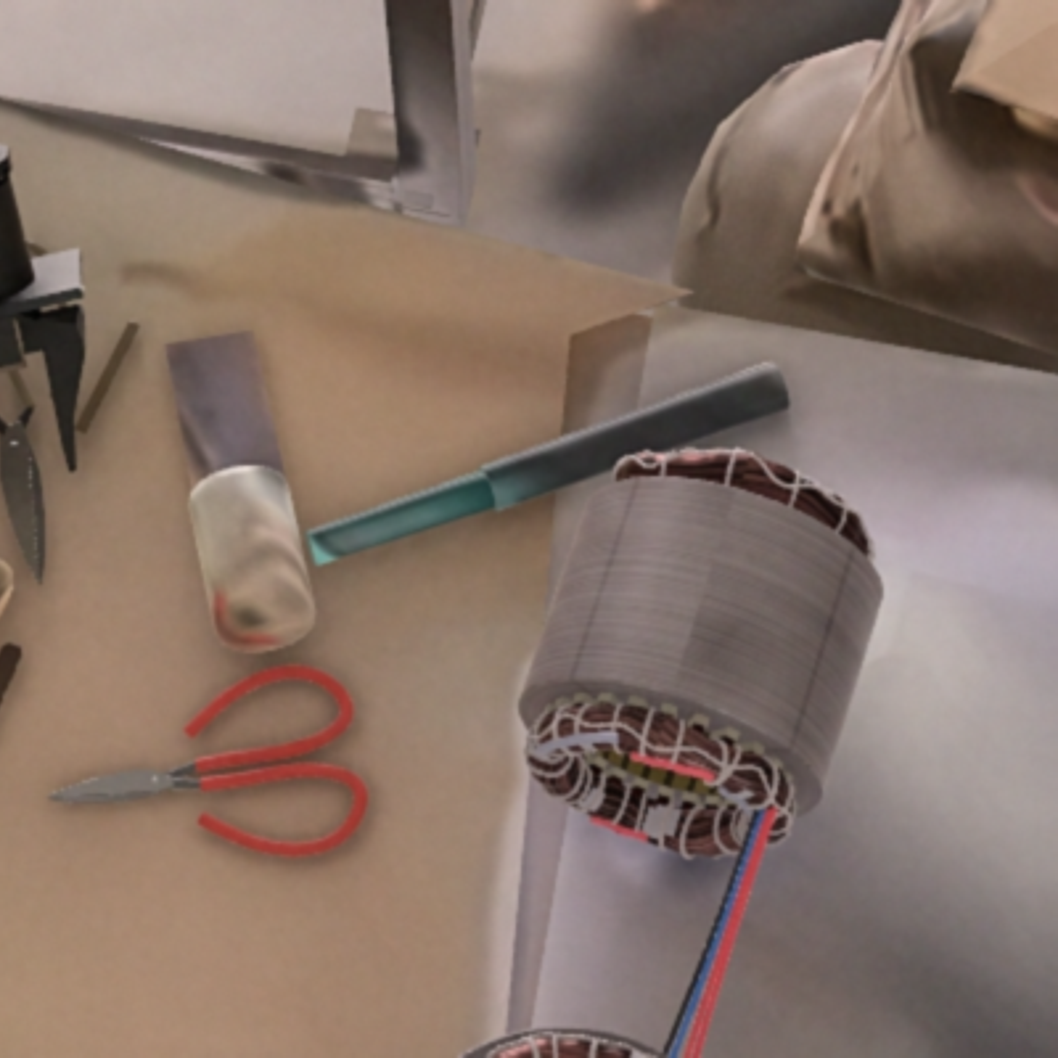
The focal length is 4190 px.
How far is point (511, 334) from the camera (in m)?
2.108
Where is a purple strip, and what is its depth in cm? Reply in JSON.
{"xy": [223, 429], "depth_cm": 209.6}
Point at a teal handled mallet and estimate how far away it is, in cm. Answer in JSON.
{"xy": [480, 495], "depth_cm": 204.8}
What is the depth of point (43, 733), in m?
2.041
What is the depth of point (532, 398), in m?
2.093
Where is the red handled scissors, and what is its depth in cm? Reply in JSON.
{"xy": [141, 784], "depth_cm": 201.9}
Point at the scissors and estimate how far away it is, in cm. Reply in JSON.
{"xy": [17, 495], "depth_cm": 208.8}
